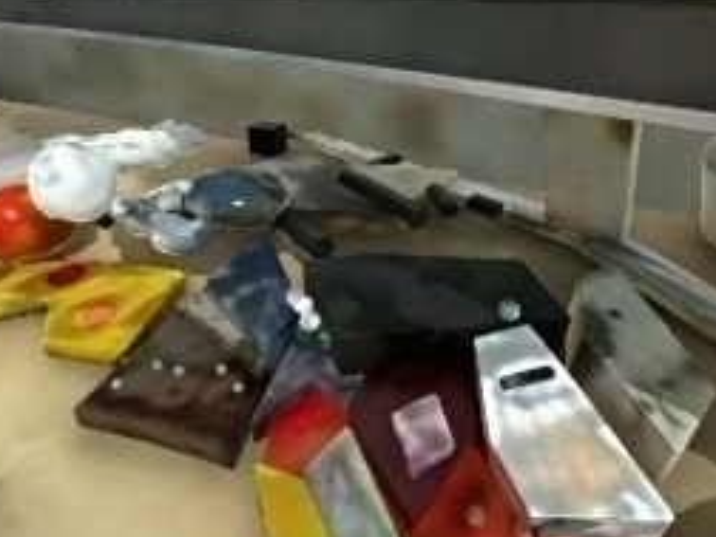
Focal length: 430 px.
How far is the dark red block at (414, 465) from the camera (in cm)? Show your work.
Real span ≈ 3.7 cm
Endpoints: (406, 363), (419, 525)
Span in the image = √((419 - 406)² + (525 - 363)²) = 163 px
Depth = focal length · real span / span in the image = 430 · 3.7 / 163 = 9.8 cm
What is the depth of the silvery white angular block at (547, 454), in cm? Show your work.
Real span ≈ 2.6 cm
Endpoints: (503, 488), (599, 416)
Span in the image = √((599 - 503)² + (488 - 416)²) = 120 px
Depth = focal length · real span / span in the image = 430 · 2.6 / 120 = 9.3 cm
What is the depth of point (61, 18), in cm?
15.1
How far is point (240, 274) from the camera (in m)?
0.148
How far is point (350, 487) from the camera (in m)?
0.093
